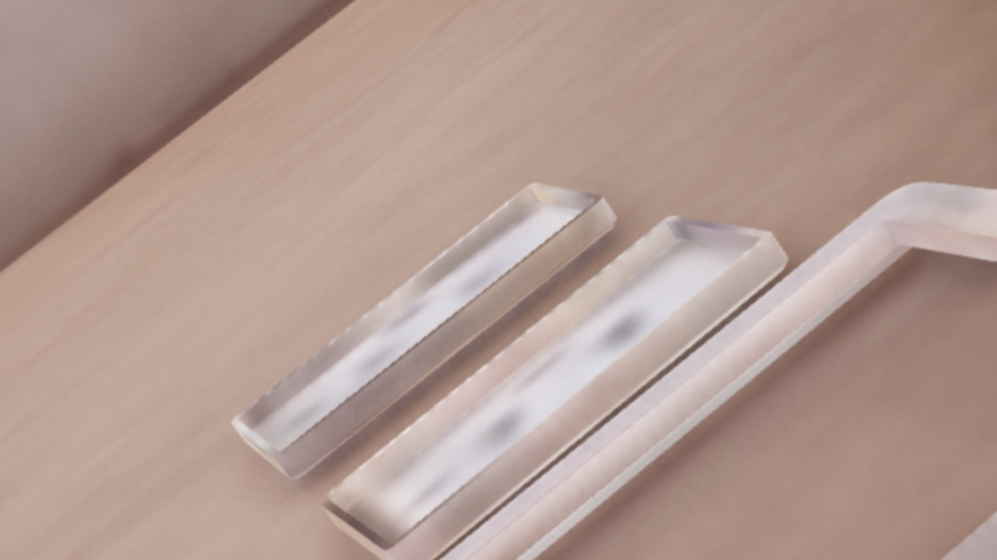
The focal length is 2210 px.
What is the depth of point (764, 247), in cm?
27.5
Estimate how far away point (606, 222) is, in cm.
33.1
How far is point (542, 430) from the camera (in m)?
0.270
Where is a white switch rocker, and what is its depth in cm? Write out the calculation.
Pixel: (426, 338)
Edges: (259, 453), (590, 192)
Span in the image = √((590 − 259)² + (453 − 192)²) = 422 px
Actual span ≈ 6.5 cm
Distance = focal length × actual span ÷ span in the image = 2210 × 6.5 ÷ 422 = 34.0 cm
